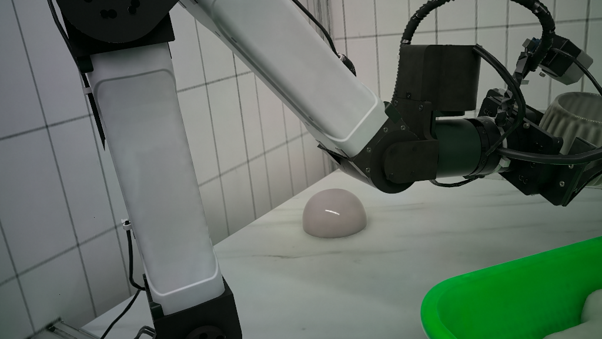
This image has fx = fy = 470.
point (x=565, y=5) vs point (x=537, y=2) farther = point (x=565, y=5)
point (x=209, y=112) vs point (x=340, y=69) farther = point (x=209, y=112)
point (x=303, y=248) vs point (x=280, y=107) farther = point (x=280, y=107)
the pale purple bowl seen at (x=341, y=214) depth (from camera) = 30.1in
